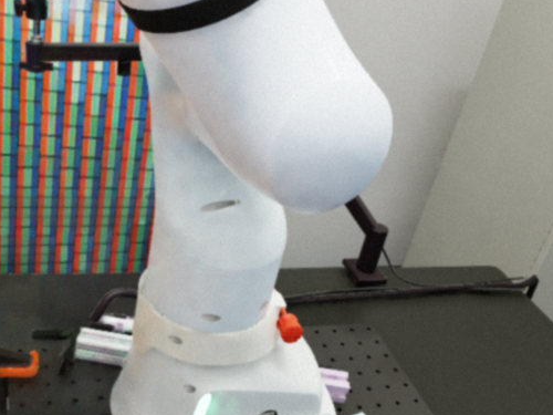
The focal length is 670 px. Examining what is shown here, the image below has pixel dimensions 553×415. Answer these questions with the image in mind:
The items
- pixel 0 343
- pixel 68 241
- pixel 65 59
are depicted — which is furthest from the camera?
pixel 68 241

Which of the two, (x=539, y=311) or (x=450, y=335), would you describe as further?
(x=539, y=311)

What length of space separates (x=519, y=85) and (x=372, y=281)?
882 millimetres

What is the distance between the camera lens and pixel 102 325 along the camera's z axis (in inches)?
28.61

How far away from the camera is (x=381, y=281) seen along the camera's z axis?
3.239 ft

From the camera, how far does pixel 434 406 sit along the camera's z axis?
797mm

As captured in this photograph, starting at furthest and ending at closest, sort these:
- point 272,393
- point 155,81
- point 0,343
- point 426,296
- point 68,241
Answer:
point 68,241 → point 426,296 → point 0,343 → point 272,393 → point 155,81

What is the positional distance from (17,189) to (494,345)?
3.075ft

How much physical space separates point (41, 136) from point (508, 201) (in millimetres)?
1095

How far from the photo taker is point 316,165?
394mm

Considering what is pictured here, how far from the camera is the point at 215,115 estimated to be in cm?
41.1

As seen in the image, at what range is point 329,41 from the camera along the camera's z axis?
1.325ft

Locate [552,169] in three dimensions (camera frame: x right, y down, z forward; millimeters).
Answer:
(626, -85, 1527)

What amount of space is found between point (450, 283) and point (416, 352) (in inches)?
8.13

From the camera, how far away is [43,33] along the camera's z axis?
3.951 ft

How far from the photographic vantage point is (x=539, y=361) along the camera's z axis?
926mm

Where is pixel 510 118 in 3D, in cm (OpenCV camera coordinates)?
(57.3, -21.7, 165.2)

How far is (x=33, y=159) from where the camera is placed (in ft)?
4.282

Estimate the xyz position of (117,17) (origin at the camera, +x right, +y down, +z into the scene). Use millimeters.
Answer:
(-294, -352, 1240)

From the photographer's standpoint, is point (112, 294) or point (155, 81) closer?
point (155, 81)

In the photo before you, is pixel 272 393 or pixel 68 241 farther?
pixel 68 241

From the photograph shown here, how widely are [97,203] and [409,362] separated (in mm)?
799

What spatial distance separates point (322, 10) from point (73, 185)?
1.049 m
